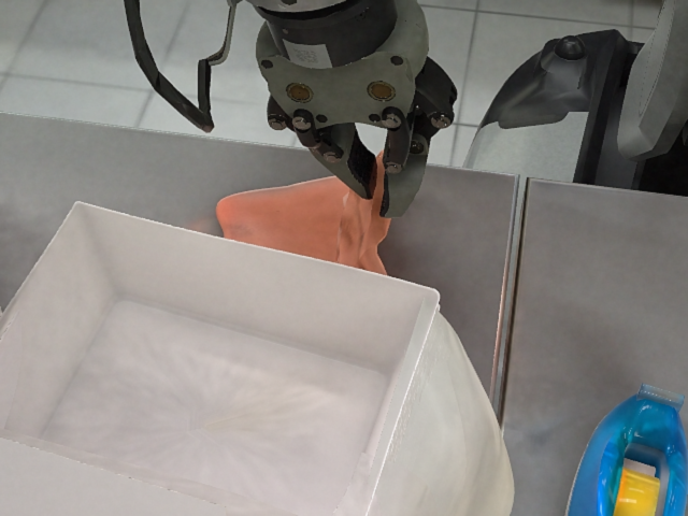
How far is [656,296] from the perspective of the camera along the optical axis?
585mm

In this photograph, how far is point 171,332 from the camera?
1.610 ft

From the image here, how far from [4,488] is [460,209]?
16.94 inches

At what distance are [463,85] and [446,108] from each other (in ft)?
4.77

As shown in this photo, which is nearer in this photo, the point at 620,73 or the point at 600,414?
the point at 600,414

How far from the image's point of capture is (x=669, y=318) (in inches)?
22.66

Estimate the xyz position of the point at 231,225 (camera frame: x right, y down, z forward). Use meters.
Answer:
(-0.071, -0.021, 0.619)

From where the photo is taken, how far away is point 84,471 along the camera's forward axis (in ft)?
0.75

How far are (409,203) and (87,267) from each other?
0.16 m

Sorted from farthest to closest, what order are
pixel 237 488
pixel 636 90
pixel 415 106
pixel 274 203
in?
pixel 636 90
pixel 274 203
pixel 415 106
pixel 237 488

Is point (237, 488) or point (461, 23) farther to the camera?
point (461, 23)

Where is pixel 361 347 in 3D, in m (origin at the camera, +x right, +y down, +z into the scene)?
(0.008, 0.043, 0.468)

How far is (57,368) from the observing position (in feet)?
1.54

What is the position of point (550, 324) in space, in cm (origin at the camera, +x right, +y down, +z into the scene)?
(12.1, 3.9, 57.7)

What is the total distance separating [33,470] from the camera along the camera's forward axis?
0.23 m

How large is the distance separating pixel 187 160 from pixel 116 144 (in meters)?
0.05

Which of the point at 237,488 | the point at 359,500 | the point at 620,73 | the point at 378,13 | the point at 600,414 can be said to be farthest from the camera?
the point at 620,73

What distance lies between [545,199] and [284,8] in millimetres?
291

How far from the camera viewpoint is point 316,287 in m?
0.46

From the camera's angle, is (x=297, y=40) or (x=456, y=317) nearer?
(x=297, y=40)

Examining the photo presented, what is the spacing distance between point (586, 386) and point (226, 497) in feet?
0.84

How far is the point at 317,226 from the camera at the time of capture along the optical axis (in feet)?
2.01

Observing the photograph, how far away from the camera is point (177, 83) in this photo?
191.2 centimetres
